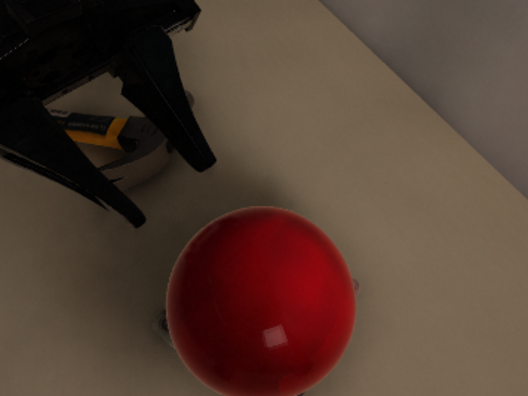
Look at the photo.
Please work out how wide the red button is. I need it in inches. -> 3.2
